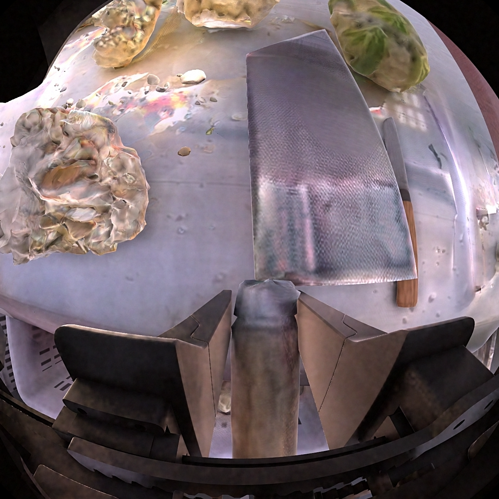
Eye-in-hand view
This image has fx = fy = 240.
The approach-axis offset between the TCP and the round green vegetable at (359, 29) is 10.1 centimetres.
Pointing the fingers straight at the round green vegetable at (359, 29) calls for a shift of 11.1 centimetres right and 22.6 centimetres up.
